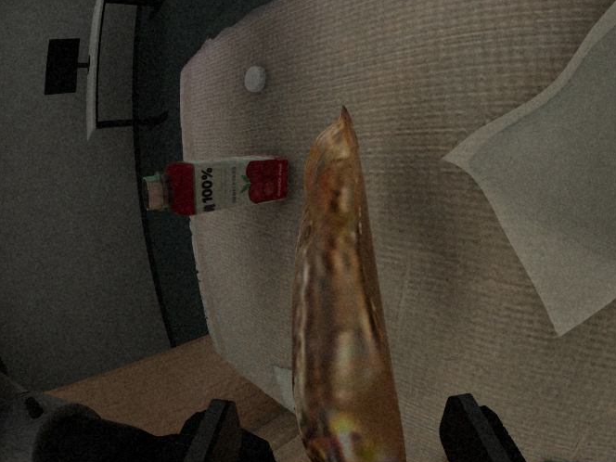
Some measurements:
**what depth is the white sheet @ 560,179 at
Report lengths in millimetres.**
Roughly 158 millimetres.

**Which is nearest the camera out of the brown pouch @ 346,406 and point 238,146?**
That would be the brown pouch @ 346,406.

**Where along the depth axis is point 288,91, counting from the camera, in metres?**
Its depth is about 0.377 metres.

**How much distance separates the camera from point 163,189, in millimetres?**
Roughly 298 millimetres.

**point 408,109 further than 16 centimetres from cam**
Yep.

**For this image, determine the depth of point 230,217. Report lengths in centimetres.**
The depth is 54.2 centimetres.

